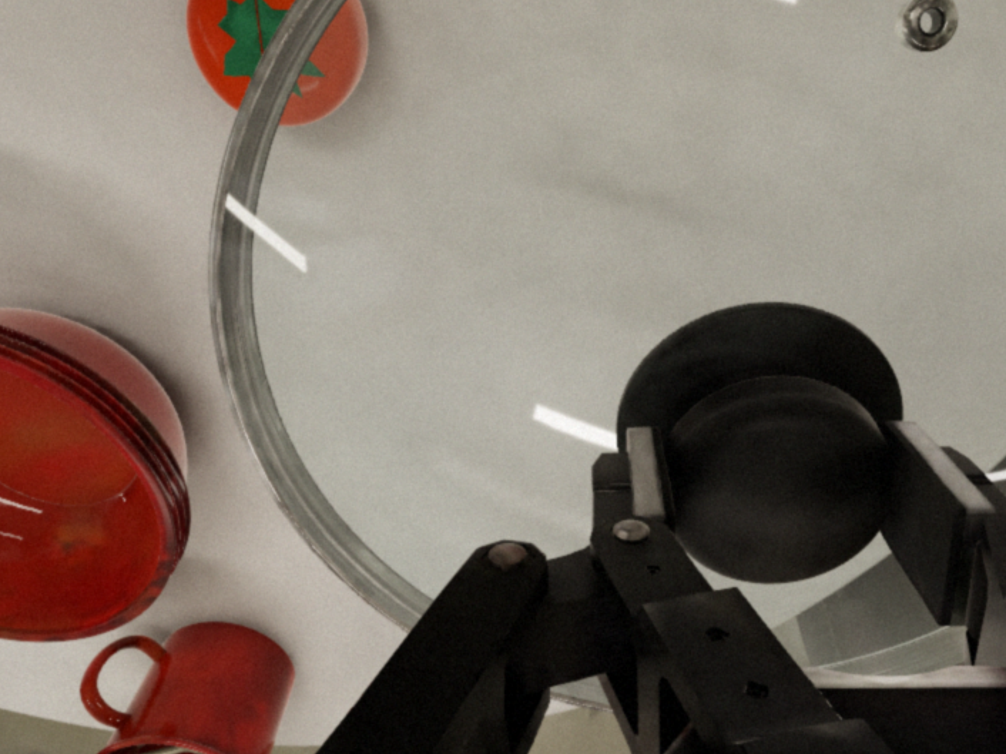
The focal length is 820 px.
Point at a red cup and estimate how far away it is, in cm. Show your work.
Location: (225, 677)
Edges: (80, 694), (271, 750)
Size in pixels = √((271 - 80)² + (750 - 694)²) = 199 px
Physical size ≈ 10.0 cm
Depth = focal length × physical size / size in pixels = 820 × 10.0 / 199 = 41.2 cm
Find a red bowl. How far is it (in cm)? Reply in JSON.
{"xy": [34, 501], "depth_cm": 40.0}
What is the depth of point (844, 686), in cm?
9.3
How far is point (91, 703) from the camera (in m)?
0.413
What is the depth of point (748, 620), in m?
0.095
